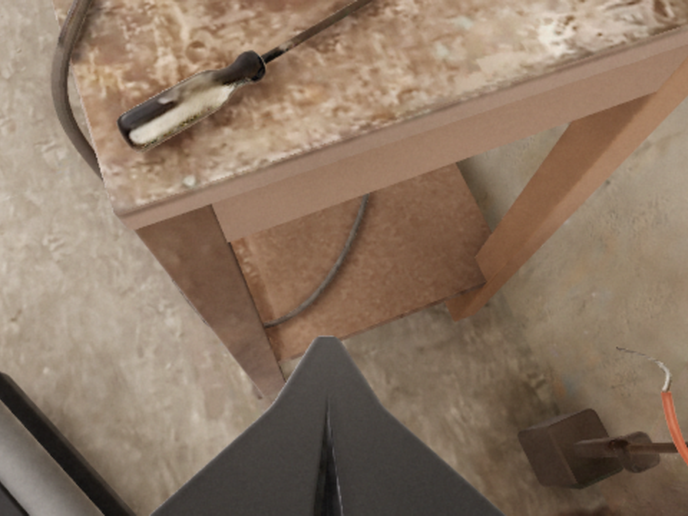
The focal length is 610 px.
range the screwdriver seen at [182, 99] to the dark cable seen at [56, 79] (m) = 0.07
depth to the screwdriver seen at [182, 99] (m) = 0.25
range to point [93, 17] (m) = 0.28
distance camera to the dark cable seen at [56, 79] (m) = 0.28
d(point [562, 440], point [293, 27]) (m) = 0.64
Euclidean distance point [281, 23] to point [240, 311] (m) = 0.22
